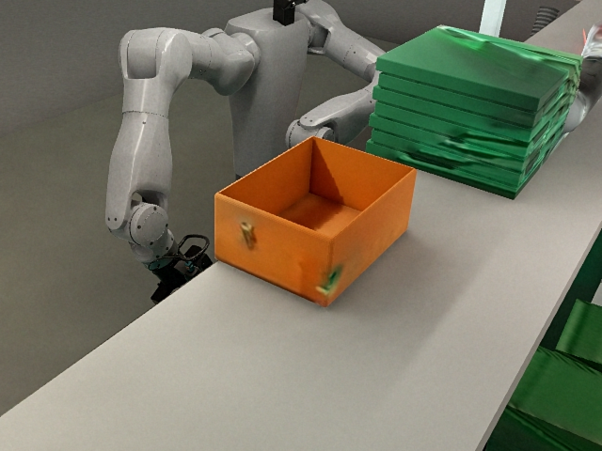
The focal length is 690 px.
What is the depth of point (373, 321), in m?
0.857
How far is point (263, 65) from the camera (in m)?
1.629
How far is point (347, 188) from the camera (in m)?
1.069
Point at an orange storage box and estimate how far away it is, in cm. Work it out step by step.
Location: (335, 189)
Opposite edges: (221, 190), (391, 244)
Size in the image = √((391 - 221)² + (244 - 190)²) = 178 px
Actual size ≈ 25.3 cm
Distance = focal length × actual size / size in the image = 690 × 25.3 / 178 = 98.1 cm
